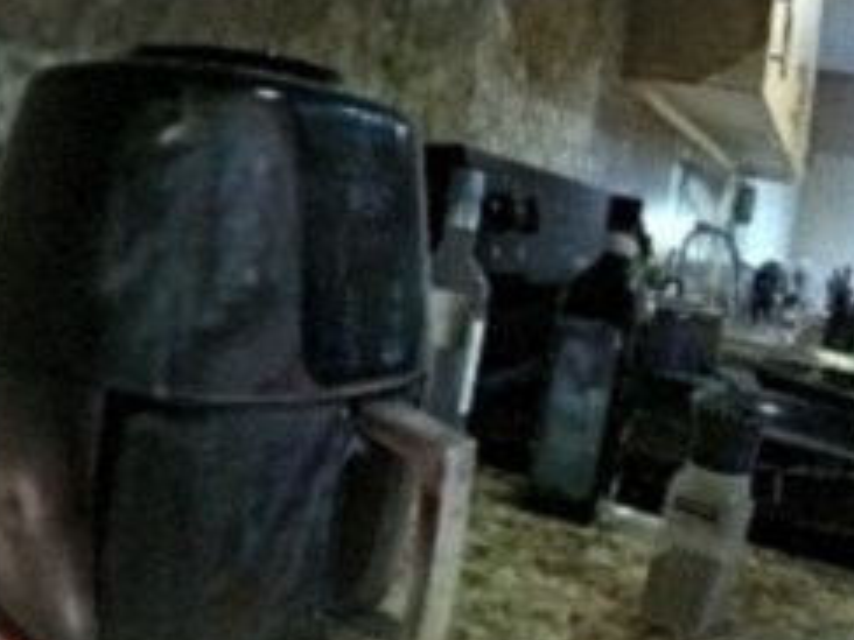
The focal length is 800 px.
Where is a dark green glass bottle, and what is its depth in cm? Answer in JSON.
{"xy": [568, 473], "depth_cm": 72.4}
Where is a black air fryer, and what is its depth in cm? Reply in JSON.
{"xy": [187, 281], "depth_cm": 34.6}
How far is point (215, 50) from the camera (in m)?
0.394
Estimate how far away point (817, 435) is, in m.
0.948
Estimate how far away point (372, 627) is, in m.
0.419
